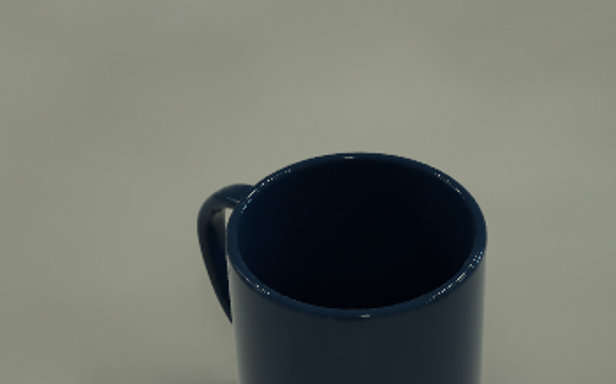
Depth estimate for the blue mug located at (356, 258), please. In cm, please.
About 57cm
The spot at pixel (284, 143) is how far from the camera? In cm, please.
About 71cm
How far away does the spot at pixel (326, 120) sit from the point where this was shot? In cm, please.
About 72cm
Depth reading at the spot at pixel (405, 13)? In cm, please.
About 79cm
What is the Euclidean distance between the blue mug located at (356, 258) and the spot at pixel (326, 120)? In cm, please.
About 16cm
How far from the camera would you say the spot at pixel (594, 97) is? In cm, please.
About 73cm
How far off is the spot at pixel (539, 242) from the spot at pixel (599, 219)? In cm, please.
About 3cm
